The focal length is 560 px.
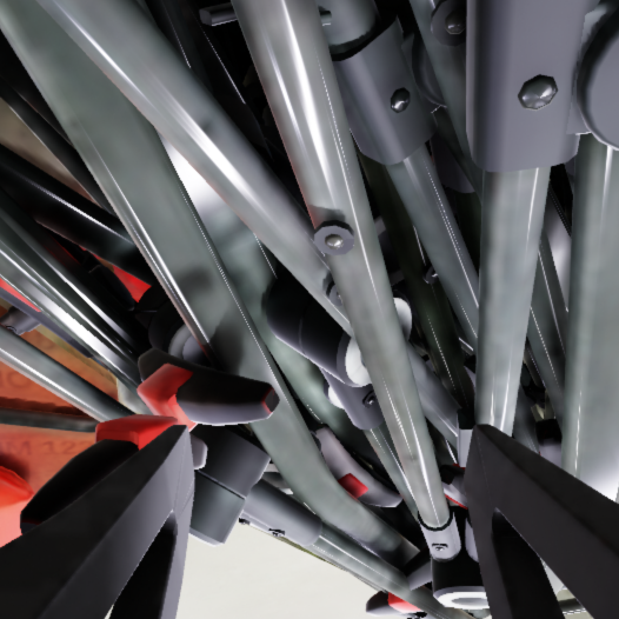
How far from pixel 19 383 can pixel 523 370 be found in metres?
0.54

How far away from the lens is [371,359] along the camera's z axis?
22.3 cm

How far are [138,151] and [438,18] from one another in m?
0.11

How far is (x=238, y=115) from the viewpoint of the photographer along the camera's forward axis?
336 mm

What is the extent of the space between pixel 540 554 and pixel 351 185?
0.372 feet

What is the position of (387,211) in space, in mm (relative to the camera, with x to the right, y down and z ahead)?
(35, -44, 253)

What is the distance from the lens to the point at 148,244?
8.65 inches

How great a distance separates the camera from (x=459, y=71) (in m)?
0.16

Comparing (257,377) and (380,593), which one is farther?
(380,593)

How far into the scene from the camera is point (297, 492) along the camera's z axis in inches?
13.78

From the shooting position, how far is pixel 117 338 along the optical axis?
1.093 ft

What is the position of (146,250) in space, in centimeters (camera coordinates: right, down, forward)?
(-6.5, -2.3, 22.2)

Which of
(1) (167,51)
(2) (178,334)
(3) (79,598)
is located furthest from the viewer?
(2) (178,334)

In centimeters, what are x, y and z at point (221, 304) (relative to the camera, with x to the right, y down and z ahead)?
(-4.0, -0.2, 25.3)

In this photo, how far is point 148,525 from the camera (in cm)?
7.3

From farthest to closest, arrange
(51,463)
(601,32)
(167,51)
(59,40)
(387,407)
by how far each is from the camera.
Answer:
(51,463) > (387,407) > (59,40) > (167,51) > (601,32)

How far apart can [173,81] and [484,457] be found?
12.0 cm

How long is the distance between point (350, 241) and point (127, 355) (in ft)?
0.72

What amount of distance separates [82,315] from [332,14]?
21.6cm

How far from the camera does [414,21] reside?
0.18 meters

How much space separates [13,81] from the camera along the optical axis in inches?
16.00

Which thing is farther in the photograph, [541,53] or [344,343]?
[344,343]

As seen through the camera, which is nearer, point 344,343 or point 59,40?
point 59,40
